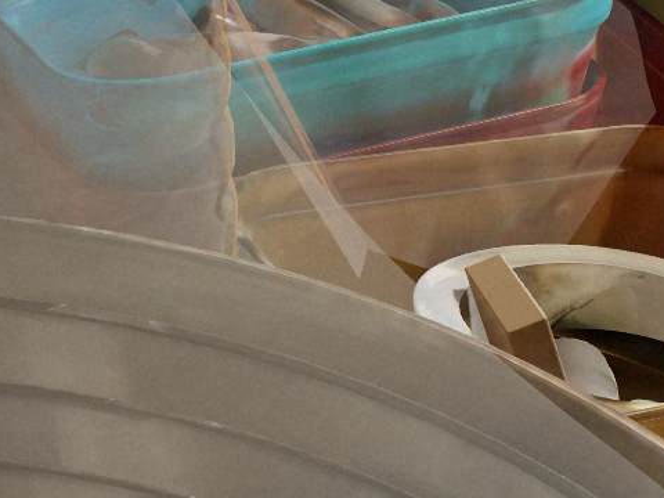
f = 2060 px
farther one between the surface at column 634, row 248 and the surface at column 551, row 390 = surface at column 634, row 248
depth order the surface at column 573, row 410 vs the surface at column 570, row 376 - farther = surface at column 570, row 376
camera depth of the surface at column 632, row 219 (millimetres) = 701
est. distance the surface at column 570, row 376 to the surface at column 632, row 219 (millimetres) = 89
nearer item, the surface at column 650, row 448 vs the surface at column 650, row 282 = surface at column 650, row 448
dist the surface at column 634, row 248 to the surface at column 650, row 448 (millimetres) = 432
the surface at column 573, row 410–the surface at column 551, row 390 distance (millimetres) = 5
